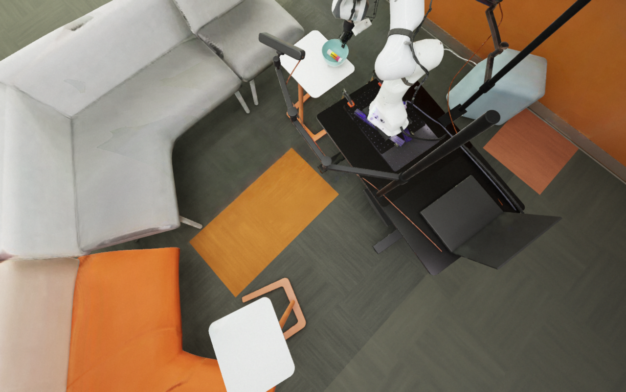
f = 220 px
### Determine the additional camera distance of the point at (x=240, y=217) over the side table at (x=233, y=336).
2.4 feet

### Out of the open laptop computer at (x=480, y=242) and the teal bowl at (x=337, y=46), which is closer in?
the open laptop computer

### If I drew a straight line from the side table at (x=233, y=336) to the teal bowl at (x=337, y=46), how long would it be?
6.0 feet

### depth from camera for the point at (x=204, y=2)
5.4 feet

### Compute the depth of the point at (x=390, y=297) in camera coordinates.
5.8 feet

